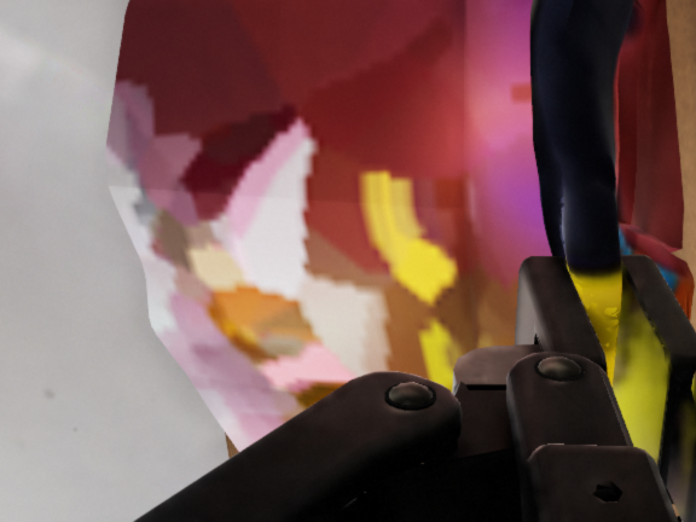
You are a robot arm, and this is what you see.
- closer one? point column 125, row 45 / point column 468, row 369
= point column 468, row 369
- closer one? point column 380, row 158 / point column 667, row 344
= point column 667, row 344
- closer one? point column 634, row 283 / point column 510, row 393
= point column 510, row 393
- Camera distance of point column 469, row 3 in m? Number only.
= 0.239
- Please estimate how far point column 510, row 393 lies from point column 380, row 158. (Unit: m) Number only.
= 0.144
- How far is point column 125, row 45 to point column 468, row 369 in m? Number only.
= 0.191
